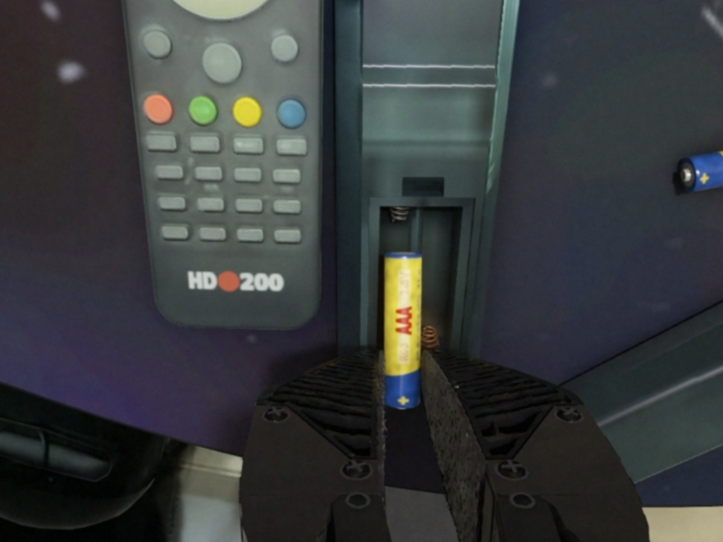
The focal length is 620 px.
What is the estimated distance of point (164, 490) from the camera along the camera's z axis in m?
1.125

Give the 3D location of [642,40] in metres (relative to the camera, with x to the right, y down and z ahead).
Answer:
(0.078, -0.064, 0.175)

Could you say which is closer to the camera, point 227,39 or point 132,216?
point 227,39

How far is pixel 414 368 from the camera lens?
0.563 ft

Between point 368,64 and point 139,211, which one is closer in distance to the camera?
point 368,64

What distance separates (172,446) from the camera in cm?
115.4

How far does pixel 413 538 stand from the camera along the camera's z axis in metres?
0.516

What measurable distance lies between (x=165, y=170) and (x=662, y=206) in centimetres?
15.0

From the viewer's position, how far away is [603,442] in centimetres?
11.4

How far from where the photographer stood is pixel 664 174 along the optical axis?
192 millimetres

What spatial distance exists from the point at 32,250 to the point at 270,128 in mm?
98

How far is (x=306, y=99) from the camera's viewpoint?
0.156 meters

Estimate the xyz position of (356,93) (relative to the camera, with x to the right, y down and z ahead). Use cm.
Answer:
(-0.1, -4.5, 15.8)

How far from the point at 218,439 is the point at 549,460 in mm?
158

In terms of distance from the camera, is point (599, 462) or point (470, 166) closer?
point (599, 462)

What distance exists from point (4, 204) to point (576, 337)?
0.194 m

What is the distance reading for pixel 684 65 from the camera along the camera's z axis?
0.583 ft
